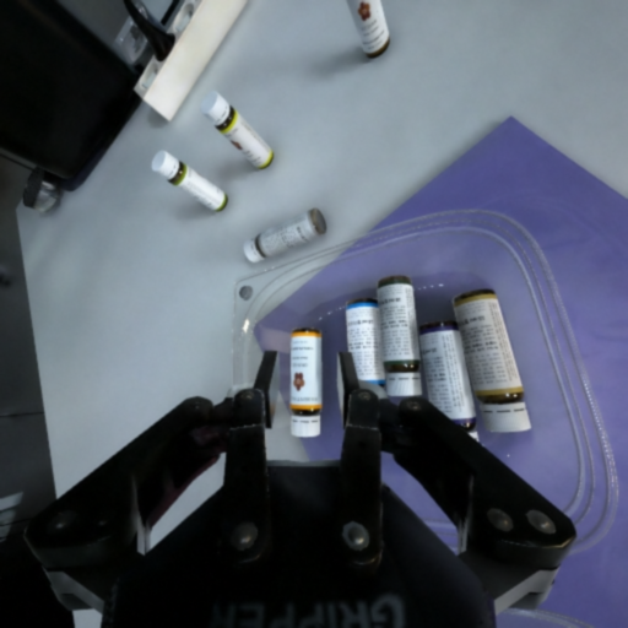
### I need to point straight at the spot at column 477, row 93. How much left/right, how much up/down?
Approximately 12.5 centimeters to the right and 16.2 centimeters up.

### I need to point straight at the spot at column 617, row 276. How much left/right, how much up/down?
Approximately 17.0 centimeters to the right and 4.9 centimeters up.

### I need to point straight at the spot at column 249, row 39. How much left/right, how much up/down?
Approximately 7.8 centimeters to the left and 27.7 centimeters up.

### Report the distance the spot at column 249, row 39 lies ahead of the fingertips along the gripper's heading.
Approx. 32.7 centimeters.

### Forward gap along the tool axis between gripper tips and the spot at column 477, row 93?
11.9 centimeters ahead.

